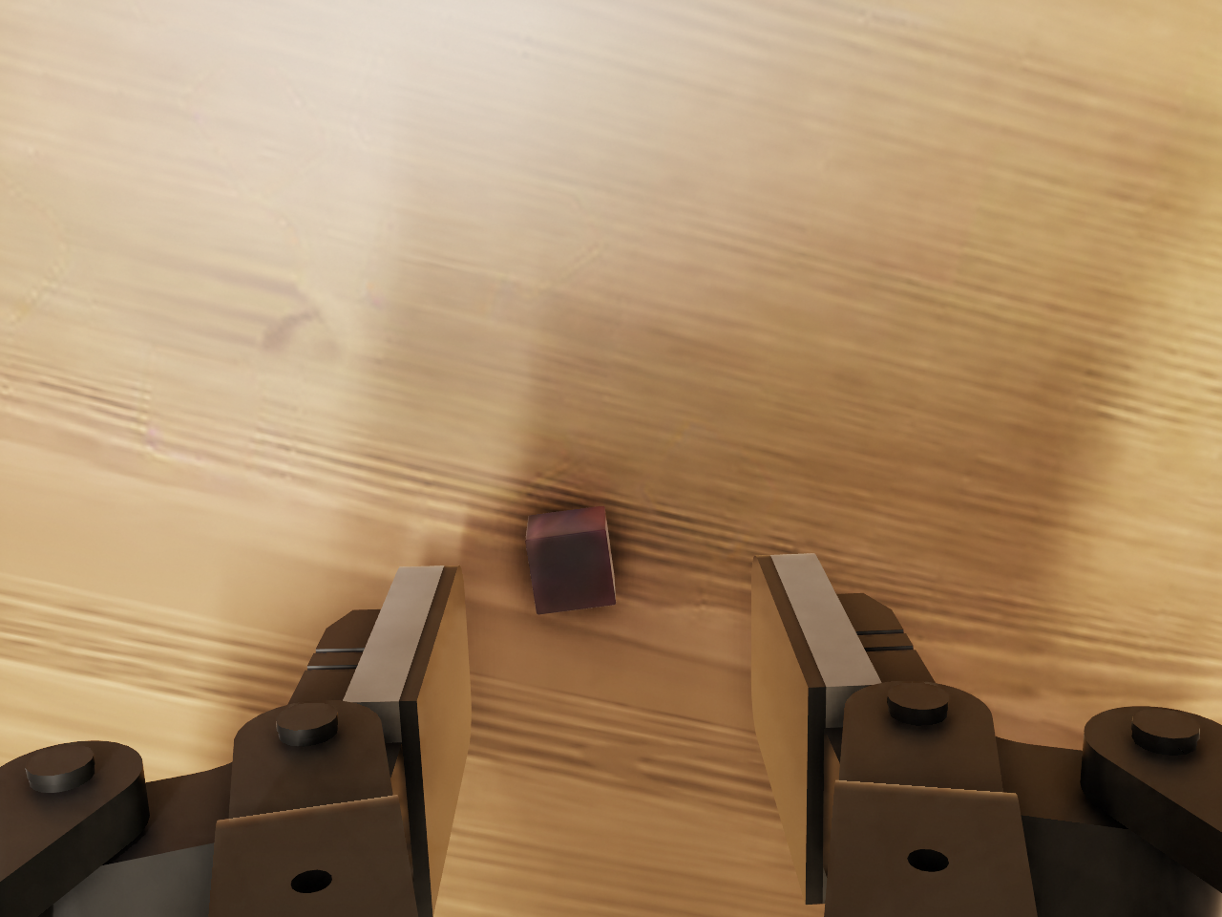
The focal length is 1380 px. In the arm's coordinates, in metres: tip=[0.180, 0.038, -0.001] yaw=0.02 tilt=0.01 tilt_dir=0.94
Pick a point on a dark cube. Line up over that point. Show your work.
Dark cube: pixel (589, 581)
Where the gripper would land: (605, 566)
Error right in the image ≈ -0.002 m
Error up in the image ≈ -0.002 m
Image right, in the arm's axes = (cos(yaw), sin(yaw)) = (cos(0.02), sin(0.02)) = (1.000, 0.020)
Image up, in the arm's axes = (-sin(yaw), cos(yaw)) = (-0.020, 1.000)
Move = error right × image right + error up × image up = -0.002 × (1.000, 0.020) + (-0.002) × (-0.020, 1.000) = (-0.002, -0.002) m
New position = tip + move = (0.180, 0.038) + (-0.002, -0.002) = (0.178, 0.036) m
Length of the move = √((-0.002)² + (-0.002)²) = 0.003 m
Lined up to begin with (within 0.02 m)? 0.003 < 0.02, so yes
